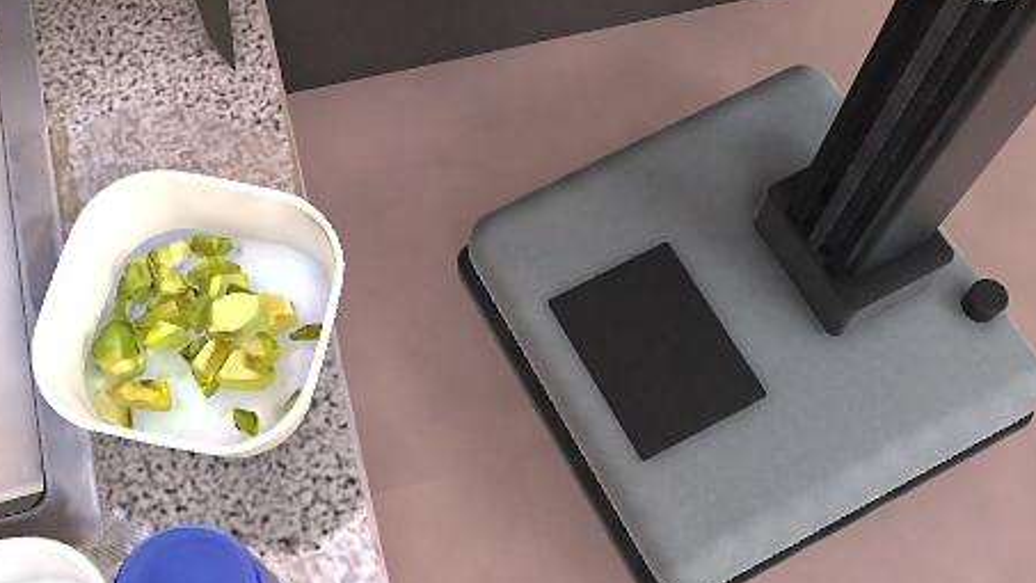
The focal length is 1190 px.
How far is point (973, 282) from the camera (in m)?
1.270
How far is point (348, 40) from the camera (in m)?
1.522
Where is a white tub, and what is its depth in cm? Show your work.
Pixel: (69, 373)
Endpoints: (157, 443), (216, 178)
Size in the image = sqrt((216 - 157)^2 + (443 - 178)^2) = 271 px
True size: about 13.1 cm
Depth = focal length * true size / size in the image = 1190 * 13.1 / 271 = 57.5 cm
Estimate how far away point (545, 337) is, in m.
1.260
